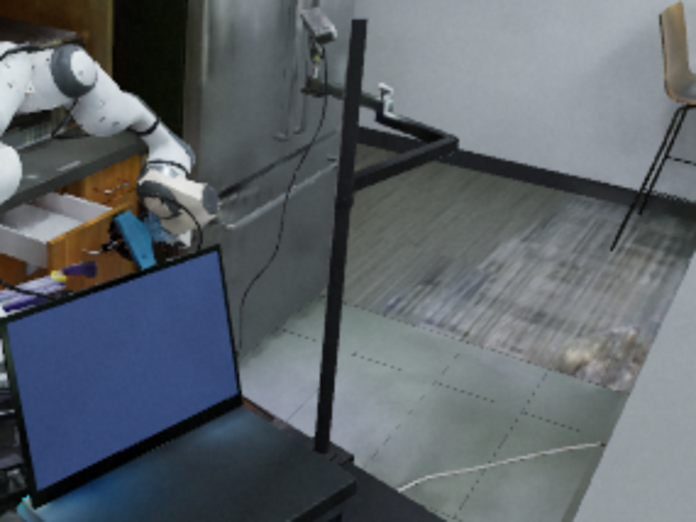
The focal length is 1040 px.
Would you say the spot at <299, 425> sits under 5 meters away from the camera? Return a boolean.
True

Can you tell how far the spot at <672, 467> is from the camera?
Approximately 1.60 meters.

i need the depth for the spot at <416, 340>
Approximately 3.72 meters.

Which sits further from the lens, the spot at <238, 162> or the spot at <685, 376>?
The spot at <238, 162>.

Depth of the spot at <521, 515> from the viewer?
Approximately 2.91 meters.

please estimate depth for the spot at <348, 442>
Approximately 3.14 meters.

